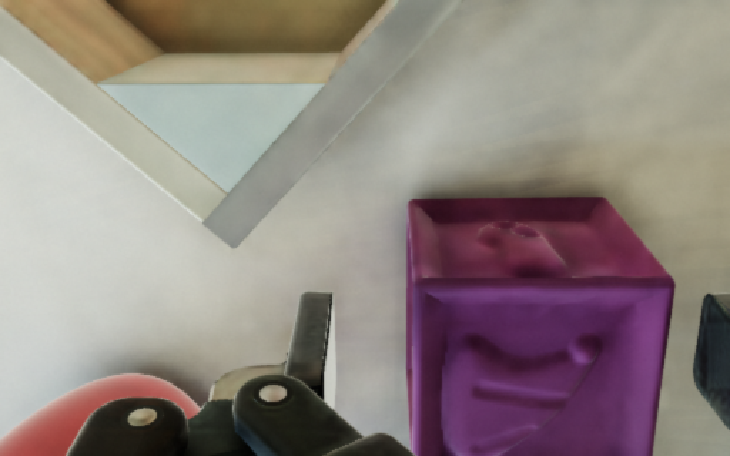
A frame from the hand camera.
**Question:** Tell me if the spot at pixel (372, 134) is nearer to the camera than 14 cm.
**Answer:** nope

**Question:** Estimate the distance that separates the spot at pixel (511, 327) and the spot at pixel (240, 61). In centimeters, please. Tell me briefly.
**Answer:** Going straight from the spot at pixel (511, 327) to the spot at pixel (240, 61) covers 8.4 cm.

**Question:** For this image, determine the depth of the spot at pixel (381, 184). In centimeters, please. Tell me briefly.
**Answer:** From where the picture was taken, the spot at pixel (381, 184) is about 20.6 cm away.

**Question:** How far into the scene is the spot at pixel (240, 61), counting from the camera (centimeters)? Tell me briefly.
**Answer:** From the lens, the spot at pixel (240, 61) is about 17.2 cm away.

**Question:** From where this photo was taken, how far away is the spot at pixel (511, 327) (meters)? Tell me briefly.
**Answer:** Along the camera's viewing axis, the spot at pixel (511, 327) is 0.164 m out.

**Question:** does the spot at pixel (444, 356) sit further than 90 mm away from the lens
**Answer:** yep

